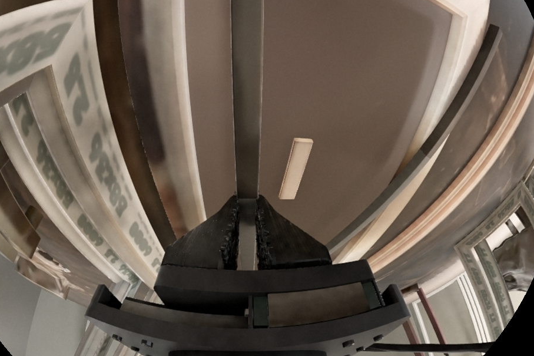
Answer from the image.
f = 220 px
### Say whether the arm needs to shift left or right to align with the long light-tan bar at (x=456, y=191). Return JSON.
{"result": "right"}

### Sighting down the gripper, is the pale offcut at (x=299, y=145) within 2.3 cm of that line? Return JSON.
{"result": false}

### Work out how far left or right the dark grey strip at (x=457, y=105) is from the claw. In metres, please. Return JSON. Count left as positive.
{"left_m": -0.213}

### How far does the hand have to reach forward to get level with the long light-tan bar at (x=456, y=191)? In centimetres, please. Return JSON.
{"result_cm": 8.6}

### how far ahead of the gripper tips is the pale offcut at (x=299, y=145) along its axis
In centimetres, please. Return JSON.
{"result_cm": 6.5}

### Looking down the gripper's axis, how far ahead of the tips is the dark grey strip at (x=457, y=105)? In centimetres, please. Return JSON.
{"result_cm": 3.5}

